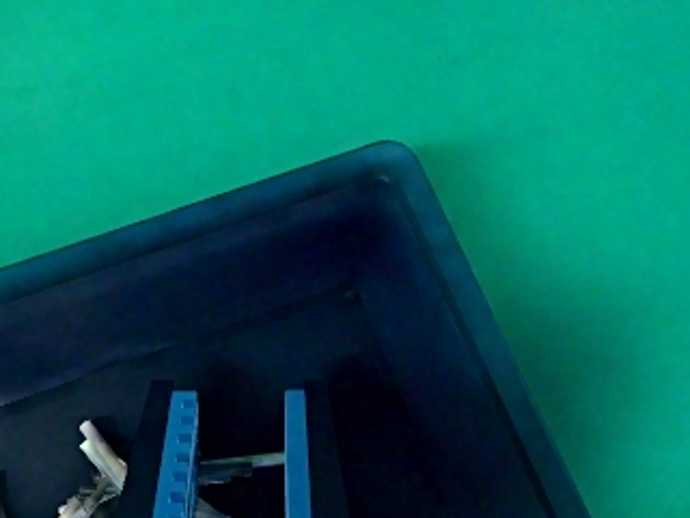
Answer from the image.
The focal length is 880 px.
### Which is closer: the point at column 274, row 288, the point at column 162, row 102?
point at column 274, row 288

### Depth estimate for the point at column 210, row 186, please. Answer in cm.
17.2

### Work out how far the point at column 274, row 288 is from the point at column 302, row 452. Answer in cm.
3.4

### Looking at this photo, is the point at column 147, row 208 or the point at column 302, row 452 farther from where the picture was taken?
point at column 147, row 208

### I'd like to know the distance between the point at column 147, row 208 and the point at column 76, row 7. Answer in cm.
5.0

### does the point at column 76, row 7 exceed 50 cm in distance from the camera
No

